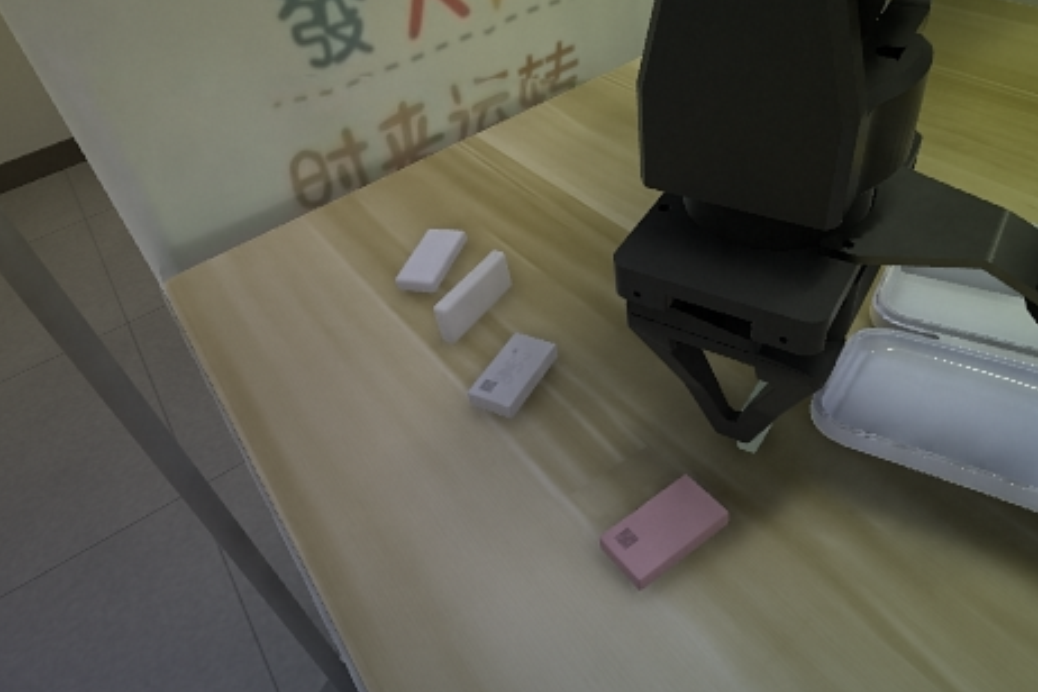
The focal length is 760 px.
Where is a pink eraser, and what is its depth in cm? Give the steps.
Pixel: (688, 504)
Edge pixels: (617, 565), (709, 495)
Size in pixels = √((709 − 617)² + (565 − 495)²) = 116 px
Physical size ≈ 4.5 cm
Distance = focal length × physical size ÷ size in pixels = 760 × 4.5 ÷ 116 = 29.5 cm
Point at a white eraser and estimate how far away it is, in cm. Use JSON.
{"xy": [421, 268], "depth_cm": 42.2}
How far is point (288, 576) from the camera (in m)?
1.170
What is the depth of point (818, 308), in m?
0.201
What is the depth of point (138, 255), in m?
1.932
